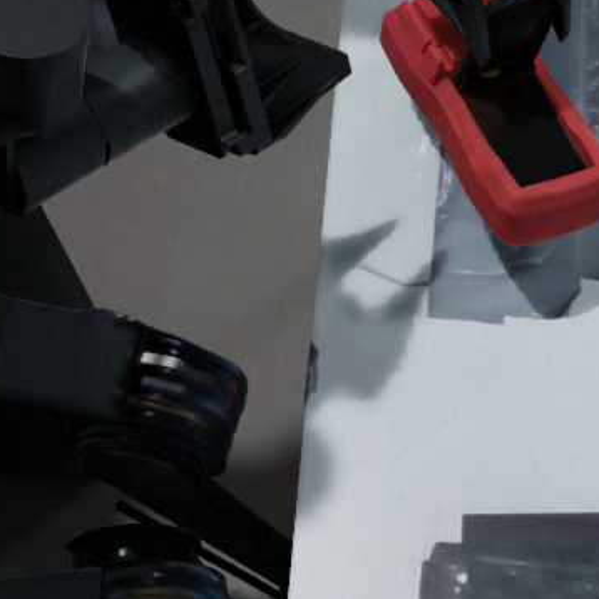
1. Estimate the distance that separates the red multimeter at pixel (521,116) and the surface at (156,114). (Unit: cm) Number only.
24.8
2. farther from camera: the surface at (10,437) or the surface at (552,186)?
surface at (10,437)
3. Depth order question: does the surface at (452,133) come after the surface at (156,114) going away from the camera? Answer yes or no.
yes
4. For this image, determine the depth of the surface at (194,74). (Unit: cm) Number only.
92.9
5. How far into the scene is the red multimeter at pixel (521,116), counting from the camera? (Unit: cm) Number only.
107.7
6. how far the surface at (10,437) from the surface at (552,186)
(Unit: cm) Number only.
58.4
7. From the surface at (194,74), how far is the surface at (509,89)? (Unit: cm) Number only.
23.5
